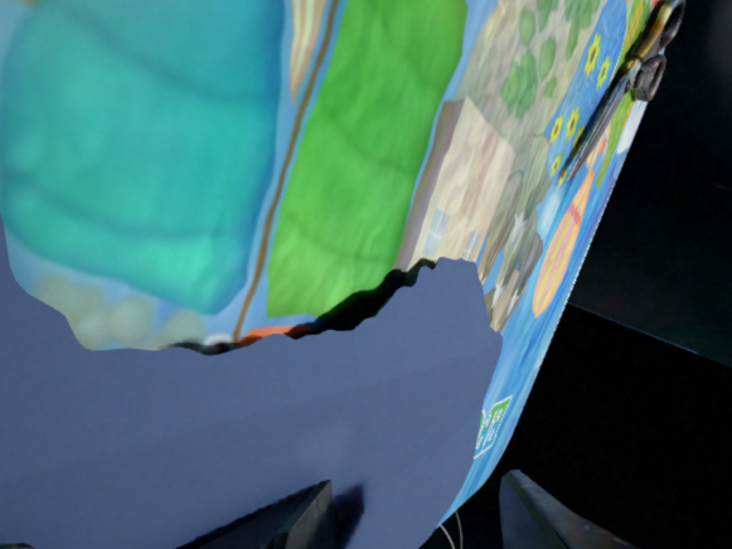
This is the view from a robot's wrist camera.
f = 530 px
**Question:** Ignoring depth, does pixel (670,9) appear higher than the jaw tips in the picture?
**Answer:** yes

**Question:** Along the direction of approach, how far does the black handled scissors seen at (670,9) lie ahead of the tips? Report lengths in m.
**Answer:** 0.293 m

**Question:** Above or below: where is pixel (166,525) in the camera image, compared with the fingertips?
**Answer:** below

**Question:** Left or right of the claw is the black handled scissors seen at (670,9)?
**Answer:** right

